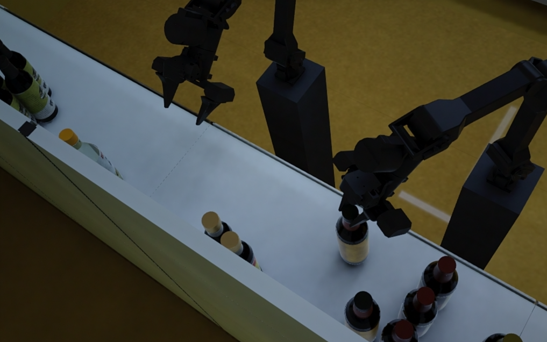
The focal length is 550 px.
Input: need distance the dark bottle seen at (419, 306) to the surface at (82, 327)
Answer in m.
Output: About 1.93 metres apart.
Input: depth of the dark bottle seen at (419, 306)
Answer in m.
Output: It's roughly 0.98 metres from the lens.
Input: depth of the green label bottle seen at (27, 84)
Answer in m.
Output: Roughly 1.44 metres from the viewpoint.
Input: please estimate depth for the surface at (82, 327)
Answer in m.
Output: Roughly 2.48 metres from the viewpoint.
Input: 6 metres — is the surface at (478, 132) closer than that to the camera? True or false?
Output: True.
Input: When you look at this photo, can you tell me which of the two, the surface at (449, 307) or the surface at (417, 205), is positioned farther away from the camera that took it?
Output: The surface at (417, 205) is farther.
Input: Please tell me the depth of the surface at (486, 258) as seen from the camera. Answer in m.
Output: The depth is 1.55 metres.
